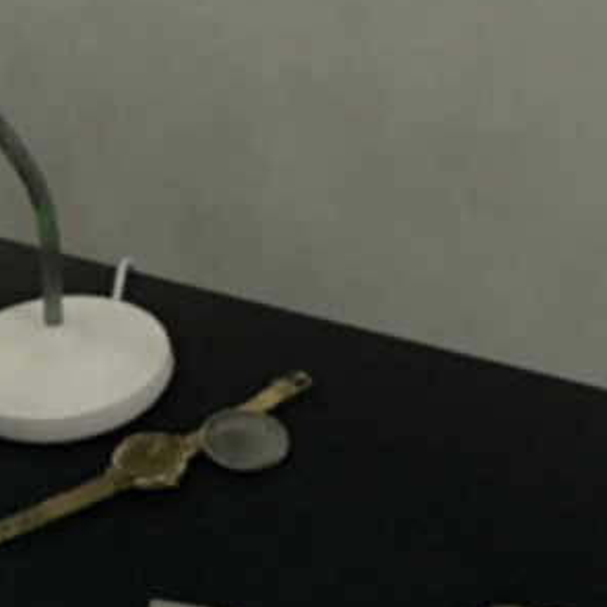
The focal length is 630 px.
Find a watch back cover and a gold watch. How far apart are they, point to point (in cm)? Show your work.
Watch back cover: pixel (236, 436), depth ≈ 27.8 cm
Gold watch: pixel (139, 469), depth ≈ 25.4 cm
Difference in the image plane ≈ 4.2 cm
Depth difference = 27.8 − 25.4 = 2.4 cm
Straight-line distance = √(difference in the image plane² + depth difference²) = √(4.2² + 2.4²) = 4.8 cm
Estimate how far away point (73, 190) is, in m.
1.040
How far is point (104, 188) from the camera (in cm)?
100.7
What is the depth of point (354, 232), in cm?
83.4
